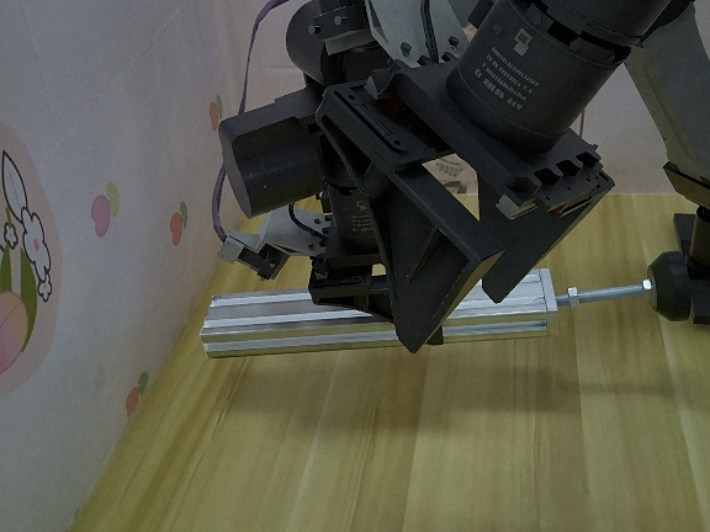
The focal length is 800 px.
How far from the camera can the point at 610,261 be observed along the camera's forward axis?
36.17 inches

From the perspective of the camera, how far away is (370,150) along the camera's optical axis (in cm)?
33.7

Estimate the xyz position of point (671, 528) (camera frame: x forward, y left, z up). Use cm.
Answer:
(60.8, -23.4, -19.5)

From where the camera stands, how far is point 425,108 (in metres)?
0.345

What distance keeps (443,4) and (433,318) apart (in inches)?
6.24

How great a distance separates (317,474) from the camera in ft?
2.225

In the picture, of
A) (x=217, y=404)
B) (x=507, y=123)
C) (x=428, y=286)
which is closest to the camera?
(x=507, y=123)

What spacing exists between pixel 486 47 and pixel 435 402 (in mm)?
465

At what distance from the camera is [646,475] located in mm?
652

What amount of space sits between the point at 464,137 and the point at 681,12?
0.392 m

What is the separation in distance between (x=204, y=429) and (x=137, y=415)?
0.073 metres

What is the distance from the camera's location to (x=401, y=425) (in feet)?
2.366

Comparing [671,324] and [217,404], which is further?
[671,324]

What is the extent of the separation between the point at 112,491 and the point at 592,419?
419 millimetres

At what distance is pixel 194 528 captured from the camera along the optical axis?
639 millimetres

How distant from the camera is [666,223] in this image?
97.9 centimetres

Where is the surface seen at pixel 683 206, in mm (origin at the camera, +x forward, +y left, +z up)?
(1010, -405, 74)

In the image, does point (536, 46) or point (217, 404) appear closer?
point (536, 46)

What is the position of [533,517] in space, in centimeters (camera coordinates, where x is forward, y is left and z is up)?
(62.5, -13.7, -19.4)

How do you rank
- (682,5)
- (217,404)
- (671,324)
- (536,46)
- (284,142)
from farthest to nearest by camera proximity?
(671,324) → (217,404) → (682,5) → (284,142) → (536,46)

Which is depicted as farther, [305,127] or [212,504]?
[212,504]

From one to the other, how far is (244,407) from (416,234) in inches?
17.60

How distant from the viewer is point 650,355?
777mm
